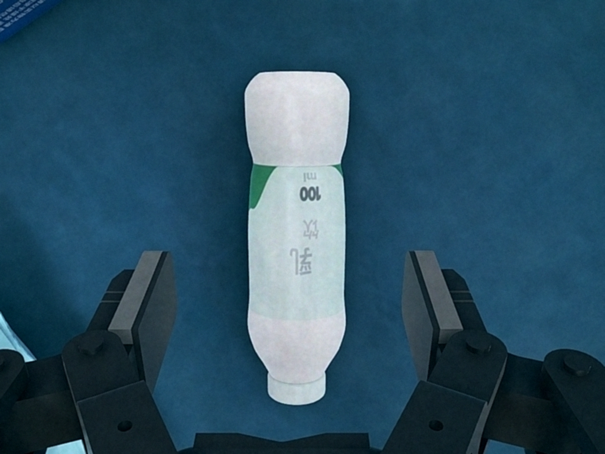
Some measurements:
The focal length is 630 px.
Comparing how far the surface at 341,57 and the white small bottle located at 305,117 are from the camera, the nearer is the white small bottle located at 305,117.
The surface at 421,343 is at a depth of 5.9 inches.
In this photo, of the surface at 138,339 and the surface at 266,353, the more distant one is the surface at 266,353.
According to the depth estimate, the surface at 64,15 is 9.2 inches from the camera.
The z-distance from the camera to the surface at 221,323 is 10.1 inches.
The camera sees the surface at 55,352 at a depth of 10.2 inches.
